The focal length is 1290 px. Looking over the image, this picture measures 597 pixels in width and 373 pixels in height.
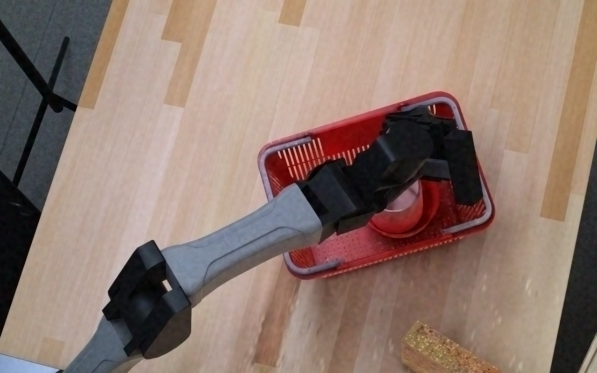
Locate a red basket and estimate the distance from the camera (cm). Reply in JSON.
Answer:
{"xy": [371, 232], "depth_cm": 182.8}

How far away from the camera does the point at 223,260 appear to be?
4.762 feet

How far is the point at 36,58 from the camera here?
286.7 cm

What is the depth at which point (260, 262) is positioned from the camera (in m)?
1.50

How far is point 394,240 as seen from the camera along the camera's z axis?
1820 millimetres

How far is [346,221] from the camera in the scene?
4.935ft

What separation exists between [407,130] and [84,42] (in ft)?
4.95

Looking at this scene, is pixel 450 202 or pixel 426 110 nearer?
pixel 426 110

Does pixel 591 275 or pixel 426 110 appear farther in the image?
pixel 591 275

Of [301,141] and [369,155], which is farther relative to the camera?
[301,141]

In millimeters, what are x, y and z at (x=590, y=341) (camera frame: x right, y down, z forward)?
(571, 303, 2522)

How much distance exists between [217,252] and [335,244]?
0.40 m

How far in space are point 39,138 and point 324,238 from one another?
4.658ft

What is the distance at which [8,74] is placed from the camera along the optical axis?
112.66 inches

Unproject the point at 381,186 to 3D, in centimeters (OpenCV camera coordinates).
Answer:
(9.7, 0.0, 150.1)

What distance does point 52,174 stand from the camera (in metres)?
2.77

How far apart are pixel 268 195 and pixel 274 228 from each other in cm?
24.0

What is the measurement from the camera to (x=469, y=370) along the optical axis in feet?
5.34
